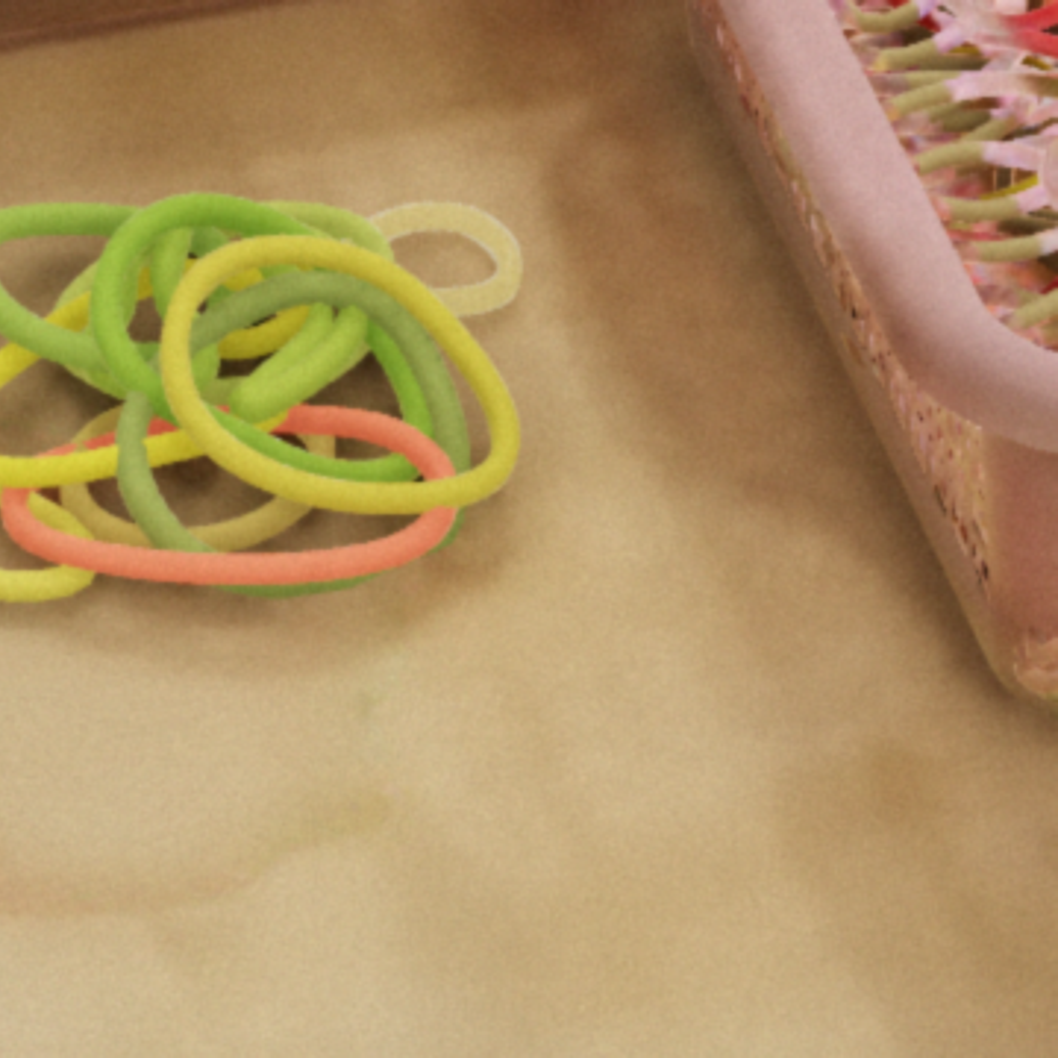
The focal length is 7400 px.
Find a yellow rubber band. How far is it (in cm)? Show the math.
Position in the image: (471, 351)
Edges: (161, 332), (519, 421)
Size in pixels = sqrt((519 - 161)**2 + (421 - 332)**2) = 369 px
Actual size ~ 3.6 cm
Depth = focal length * actual size / size in pixels = 7400 * 3.6 / 369 = 72.2 cm
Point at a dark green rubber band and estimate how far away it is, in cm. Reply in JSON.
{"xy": [386, 315], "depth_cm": 72.4}
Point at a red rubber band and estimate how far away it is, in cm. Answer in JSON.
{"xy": [418, 530], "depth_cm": 70.3}
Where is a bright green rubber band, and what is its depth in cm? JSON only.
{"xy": [121, 251], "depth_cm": 72.4}
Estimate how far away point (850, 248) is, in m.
0.671
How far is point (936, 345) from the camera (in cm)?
65.6
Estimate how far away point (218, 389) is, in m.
0.723
